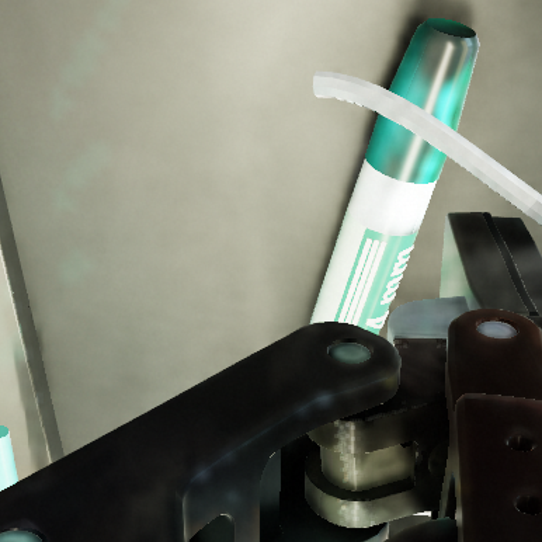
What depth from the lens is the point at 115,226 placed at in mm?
263

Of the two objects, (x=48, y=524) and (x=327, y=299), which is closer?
(x=48, y=524)

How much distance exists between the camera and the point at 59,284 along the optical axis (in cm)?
27.2

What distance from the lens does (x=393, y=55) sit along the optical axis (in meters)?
0.24

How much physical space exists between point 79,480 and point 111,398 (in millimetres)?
195

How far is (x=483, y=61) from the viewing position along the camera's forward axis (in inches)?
9.39

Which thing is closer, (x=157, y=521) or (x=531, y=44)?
(x=157, y=521)

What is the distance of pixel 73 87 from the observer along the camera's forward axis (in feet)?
0.80

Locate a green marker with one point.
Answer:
(374, 205)

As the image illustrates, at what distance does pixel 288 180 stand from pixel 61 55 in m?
0.06

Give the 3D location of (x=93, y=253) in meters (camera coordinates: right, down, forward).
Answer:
(-0.046, -0.005, 0.267)

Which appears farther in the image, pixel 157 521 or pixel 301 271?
pixel 301 271

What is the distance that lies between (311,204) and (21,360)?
0.279 ft

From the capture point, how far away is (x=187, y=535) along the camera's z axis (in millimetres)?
102

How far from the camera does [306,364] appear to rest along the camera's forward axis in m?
0.12

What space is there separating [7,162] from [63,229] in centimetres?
2.2

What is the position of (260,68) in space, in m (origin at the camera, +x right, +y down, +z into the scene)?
(-0.002, -0.047, 0.240)

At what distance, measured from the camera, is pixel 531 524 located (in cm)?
8.9
